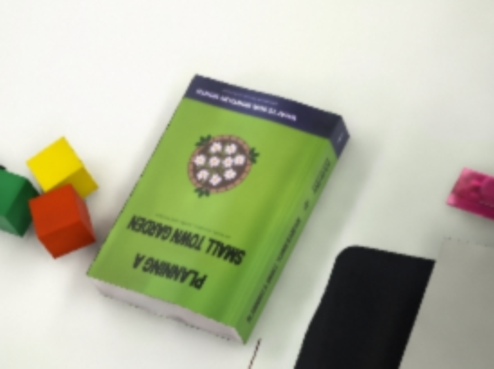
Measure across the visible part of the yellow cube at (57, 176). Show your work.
Actual span ≈ 5.1 cm
Opposite edges: (41, 188), (81, 162)
Span in pixels = √((81 - 41)² + (188 - 162)²) = 48 px
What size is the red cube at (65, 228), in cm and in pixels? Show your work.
Actual span ≈ 6.6 cm
Opposite edges: (50, 192), (74, 249)
Span in pixels = √((74 - 50)² + (249 - 192)²) = 62 px
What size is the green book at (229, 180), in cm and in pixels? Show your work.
Actual span ≈ 25.9 cm
Opposite edges: (162, 316), (273, 95)
Span in pixels = √((273 - 162)² + (316 - 95)²) = 247 px
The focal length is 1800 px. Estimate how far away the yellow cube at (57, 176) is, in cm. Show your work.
Depth = focal length · actual span / span in pixels = 1800 · 5.1 / 48 = 191.2 cm
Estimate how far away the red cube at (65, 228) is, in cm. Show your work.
Depth = focal length · actual span / span in pixels = 1800 · 6.6 / 62 = 191.6 cm
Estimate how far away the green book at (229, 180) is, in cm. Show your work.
Depth = focal length · actual span / span in pixels = 1800 · 25.9 / 247 = 188.7 cm
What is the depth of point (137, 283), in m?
1.81
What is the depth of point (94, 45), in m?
2.06
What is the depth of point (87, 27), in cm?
207.4
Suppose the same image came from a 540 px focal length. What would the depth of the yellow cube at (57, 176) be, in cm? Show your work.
Depth = focal length · actual span / span in pixels = 540 · 5.1 / 48 = 57.4 cm
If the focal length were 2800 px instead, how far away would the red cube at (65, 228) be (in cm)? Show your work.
Depth = focal length · actual span / span in pixels = 2800 · 6.6 / 62 = 298.1 cm
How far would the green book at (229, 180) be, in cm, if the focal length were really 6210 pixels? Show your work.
Depth = focal length · actual span / span in pixels = 6210 · 25.9 / 247 = 651.2 cm
